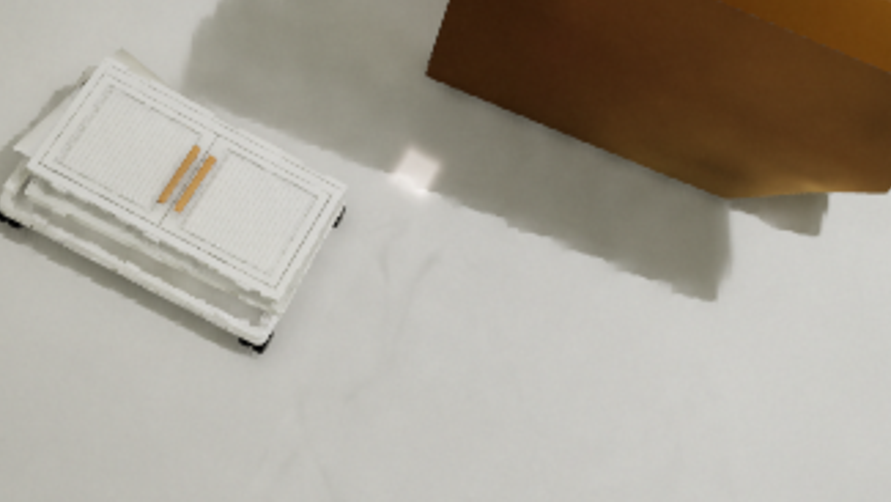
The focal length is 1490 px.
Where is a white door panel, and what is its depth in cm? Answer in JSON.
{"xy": [146, 157], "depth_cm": 195.5}
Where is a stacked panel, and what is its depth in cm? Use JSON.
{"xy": [47, 198], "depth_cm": 192.5}
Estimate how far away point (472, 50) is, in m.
2.151
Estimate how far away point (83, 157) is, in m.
1.932
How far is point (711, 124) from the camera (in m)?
2.143
